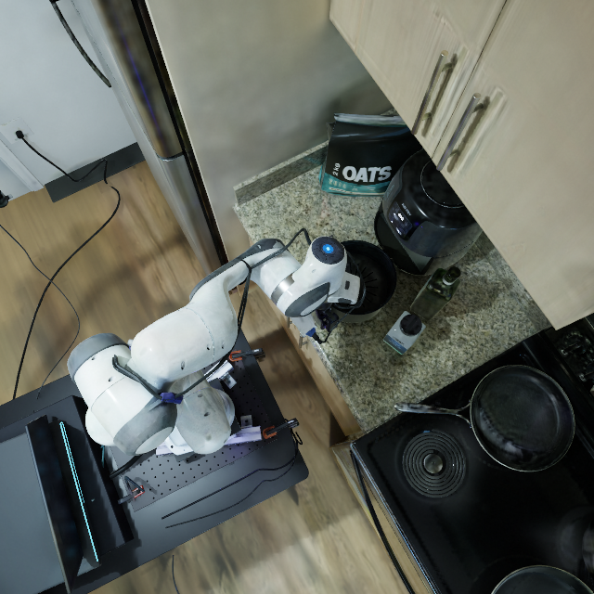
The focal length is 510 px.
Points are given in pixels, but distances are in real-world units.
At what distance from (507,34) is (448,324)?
3.165 feet

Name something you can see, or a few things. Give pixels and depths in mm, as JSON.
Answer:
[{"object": "dark green glass bottle", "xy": [424, 308], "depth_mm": 1473}, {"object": "appliance door", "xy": [150, 107], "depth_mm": 1133}, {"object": "black frying pan", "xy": [519, 432], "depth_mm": 1383}]

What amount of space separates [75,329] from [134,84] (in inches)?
66.52

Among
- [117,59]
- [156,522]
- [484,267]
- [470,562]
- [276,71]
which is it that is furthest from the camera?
[484,267]

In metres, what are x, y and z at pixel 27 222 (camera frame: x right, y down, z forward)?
(-1.380, -0.383, 2.631)

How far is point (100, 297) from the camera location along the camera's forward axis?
2517mm

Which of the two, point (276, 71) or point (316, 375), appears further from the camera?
point (316, 375)

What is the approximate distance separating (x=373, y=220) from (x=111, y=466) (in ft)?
3.587

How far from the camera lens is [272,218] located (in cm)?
163.9

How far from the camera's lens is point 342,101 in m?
1.461

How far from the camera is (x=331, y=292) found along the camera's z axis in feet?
3.687

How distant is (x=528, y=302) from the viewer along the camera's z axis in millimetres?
1511

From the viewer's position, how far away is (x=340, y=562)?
218.3 cm

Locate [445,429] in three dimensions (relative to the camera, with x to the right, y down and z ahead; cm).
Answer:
(40.6, 36.1, 140.2)

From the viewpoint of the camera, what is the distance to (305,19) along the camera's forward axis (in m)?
1.103

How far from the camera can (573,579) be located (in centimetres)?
124.8

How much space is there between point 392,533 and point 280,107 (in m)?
1.254

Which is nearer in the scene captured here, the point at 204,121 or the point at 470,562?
the point at 204,121
